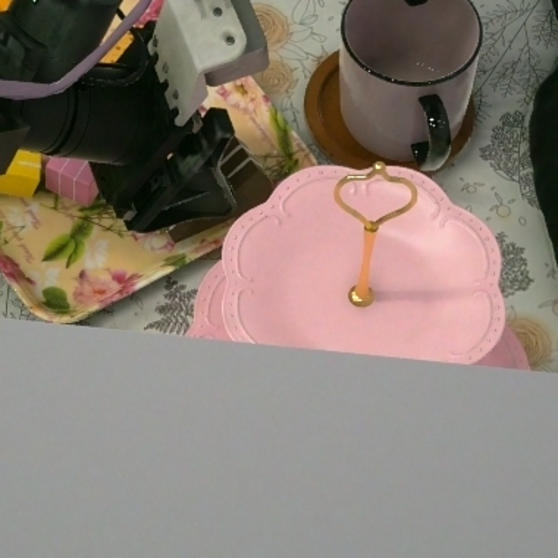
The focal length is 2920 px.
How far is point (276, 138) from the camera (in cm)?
188.3
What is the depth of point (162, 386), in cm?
73.7
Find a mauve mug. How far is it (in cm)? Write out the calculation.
Pixel: (417, 46)
Edge pixels: (339, 70), (474, 76)
Span in the image = sqrt((474 - 339)^2 + (76 - 70)^2) = 135 px
Real span: about 8.5 cm
Depth = focal length * real span / span in the image = 2920 * 8.5 / 135 = 183.9 cm
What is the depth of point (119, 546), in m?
0.81
